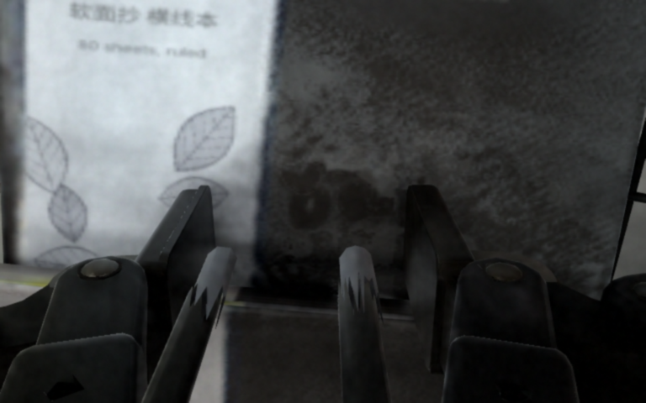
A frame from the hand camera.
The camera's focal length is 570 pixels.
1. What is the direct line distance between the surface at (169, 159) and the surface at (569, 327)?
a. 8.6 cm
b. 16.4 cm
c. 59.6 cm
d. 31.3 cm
a
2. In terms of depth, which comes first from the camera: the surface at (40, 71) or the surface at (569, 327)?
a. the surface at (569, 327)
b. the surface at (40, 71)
a
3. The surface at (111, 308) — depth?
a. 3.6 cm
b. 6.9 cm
b
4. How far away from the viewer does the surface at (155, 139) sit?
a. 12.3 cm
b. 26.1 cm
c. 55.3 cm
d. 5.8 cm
a
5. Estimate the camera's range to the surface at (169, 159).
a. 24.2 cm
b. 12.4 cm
b
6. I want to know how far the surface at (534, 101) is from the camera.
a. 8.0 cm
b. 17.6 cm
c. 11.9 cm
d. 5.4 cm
c
